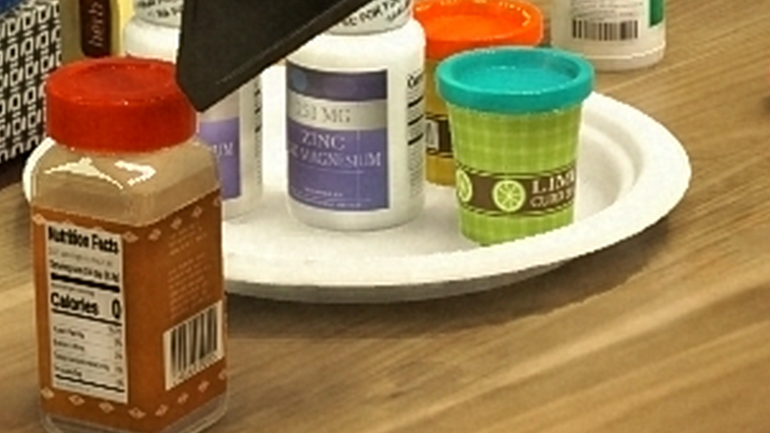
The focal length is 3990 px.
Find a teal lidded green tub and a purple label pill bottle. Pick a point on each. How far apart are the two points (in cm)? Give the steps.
Teal lidded green tub: pixel (531, 177), depth ~ 127.4 cm
Purple label pill bottle: pixel (330, 131), depth ~ 129.2 cm
Difference in the image plane ~ 6.5 cm
Depth difference = 129.2 - 127.4 = 1.8 cm
Total distance = sqrt(difference in the image plane**2 + depth difference**2) = sqrt(6.5**2 + 1.8**2) = 6.7 cm
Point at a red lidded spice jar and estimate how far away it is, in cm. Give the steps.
Location: (100, 210)
Opposite edges: (36, 301), (223, 294)
Apparent size = sqrt((223 - 36)**2 + (301 - 294)**2) = 187 px
Real size ~ 5.5 cm
Depth = focal length * real size / apparent size = 3990 * 5.5 / 187 = 117.4 cm
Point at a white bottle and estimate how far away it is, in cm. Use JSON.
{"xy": [605, 8], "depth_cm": 144.9}
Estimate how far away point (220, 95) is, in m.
1.077
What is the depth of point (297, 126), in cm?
130.1
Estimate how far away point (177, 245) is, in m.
1.125
